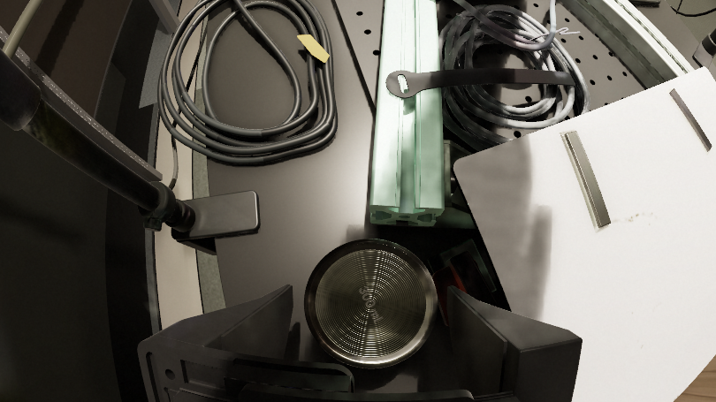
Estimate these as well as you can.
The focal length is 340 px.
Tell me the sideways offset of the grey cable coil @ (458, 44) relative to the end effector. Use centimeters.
6.2 centimeters to the right

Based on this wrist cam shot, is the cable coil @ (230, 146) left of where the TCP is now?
yes

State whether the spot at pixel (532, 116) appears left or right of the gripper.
right

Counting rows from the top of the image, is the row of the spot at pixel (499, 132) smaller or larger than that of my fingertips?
smaller

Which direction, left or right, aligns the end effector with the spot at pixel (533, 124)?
right

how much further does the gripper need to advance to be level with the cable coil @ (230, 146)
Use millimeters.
68 millimeters

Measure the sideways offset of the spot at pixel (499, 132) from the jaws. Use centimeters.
9.1 centimeters to the right

